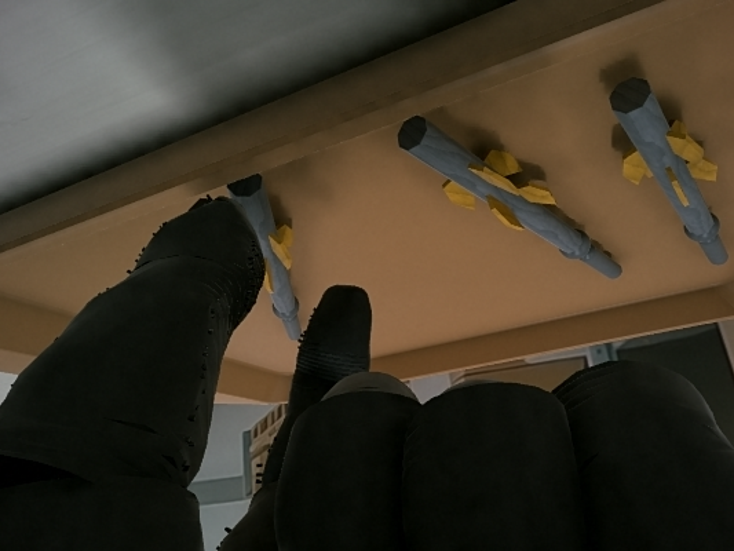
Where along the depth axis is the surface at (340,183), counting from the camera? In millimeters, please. approximately 184 millimeters
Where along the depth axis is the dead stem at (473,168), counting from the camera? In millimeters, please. approximately 153 millimeters
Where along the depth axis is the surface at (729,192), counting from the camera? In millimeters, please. approximately 214 millimeters
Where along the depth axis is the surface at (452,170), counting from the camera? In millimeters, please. approximately 152 millimeters
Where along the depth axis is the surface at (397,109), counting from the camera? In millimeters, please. approximately 119 millimeters
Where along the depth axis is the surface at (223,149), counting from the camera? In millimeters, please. approximately 147 millimeters
